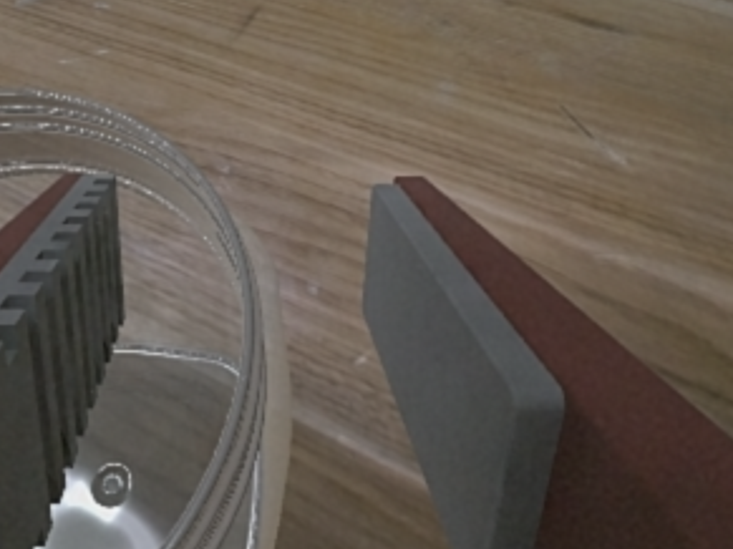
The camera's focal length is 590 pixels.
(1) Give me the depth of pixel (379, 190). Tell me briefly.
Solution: That's 71 mm.
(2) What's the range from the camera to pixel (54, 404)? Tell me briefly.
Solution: Roughly 46 mm.
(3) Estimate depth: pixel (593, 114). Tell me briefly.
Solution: 284 mm or so.
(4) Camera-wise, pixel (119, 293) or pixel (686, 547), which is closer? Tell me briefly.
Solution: I'd say pixel (686, 547).
